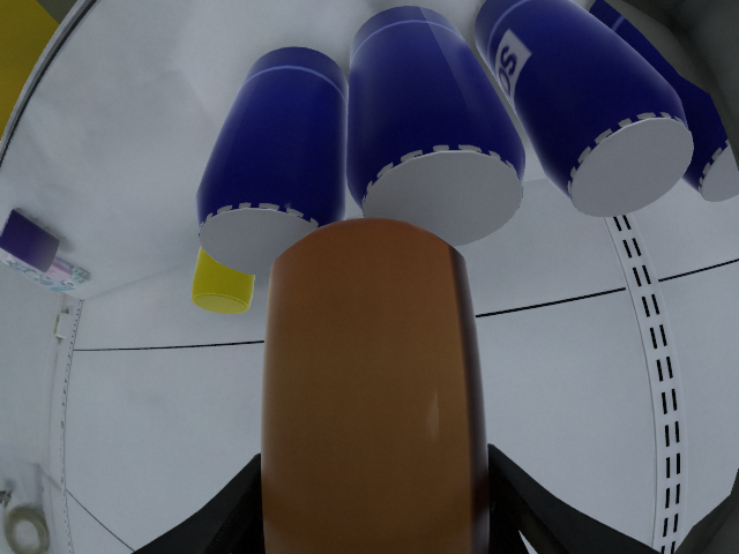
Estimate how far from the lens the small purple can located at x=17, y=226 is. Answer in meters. 0.212 m
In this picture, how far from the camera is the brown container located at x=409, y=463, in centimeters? 5.5 cm
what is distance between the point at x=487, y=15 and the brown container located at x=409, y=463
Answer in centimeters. 18.0 cm
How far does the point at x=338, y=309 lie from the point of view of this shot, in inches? 2.7 in
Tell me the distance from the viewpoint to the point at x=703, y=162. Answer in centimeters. 6.9 cm
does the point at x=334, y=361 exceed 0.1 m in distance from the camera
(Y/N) N
